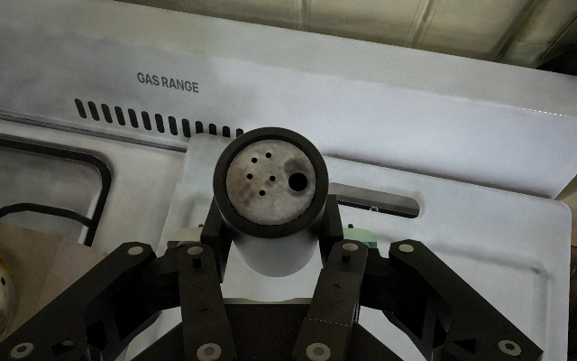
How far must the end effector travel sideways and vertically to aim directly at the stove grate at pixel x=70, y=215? Move the gripper 0.161m to the left and 0.079m down.
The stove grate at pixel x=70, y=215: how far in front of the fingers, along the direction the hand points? Looks like 0.138m.
